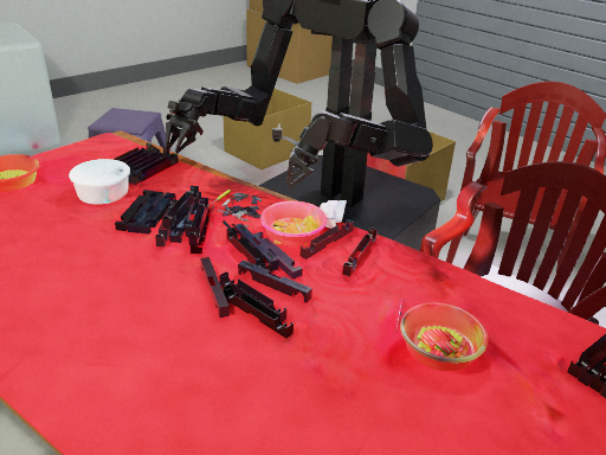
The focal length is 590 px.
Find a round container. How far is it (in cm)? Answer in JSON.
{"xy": [476, 331], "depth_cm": 120.8}
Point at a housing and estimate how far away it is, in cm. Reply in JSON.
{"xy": [285, 260], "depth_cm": 141.4}
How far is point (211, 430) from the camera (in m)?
1.008
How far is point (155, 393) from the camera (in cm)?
107.2
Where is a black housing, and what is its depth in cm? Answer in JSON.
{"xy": [147, 206], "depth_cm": 160.4}
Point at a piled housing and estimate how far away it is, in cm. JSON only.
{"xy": [204, 202], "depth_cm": 159.3}
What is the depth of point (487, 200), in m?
2.157
